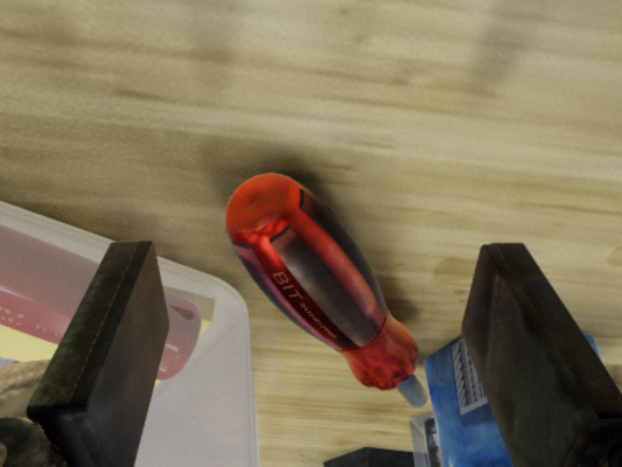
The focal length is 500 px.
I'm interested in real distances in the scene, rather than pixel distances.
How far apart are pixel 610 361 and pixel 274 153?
0.671 ft

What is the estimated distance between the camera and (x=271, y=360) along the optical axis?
24.9 cm

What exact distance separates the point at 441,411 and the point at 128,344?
0.585 feet

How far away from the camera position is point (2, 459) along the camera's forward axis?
4.9 cm

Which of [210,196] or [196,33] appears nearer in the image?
[196,33]

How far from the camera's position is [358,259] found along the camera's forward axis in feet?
0.484

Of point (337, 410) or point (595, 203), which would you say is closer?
point (595, 203)

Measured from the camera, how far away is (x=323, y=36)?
112 mm

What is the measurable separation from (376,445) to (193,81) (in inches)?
12.41

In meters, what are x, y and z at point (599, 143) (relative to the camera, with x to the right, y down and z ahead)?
(0.077, -0.024, 0.137)

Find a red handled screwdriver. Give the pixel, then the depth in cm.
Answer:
(351, 319), 15.3 cm

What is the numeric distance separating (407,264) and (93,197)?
0.109 meters

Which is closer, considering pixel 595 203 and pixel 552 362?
pixel 552 362

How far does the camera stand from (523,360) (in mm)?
72

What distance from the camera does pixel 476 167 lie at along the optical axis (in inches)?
5.69

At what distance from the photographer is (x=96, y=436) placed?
0.060 meters

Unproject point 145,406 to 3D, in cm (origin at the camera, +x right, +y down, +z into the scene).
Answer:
(-2.7, 2.8, 8.0)

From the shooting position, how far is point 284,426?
0.331 m
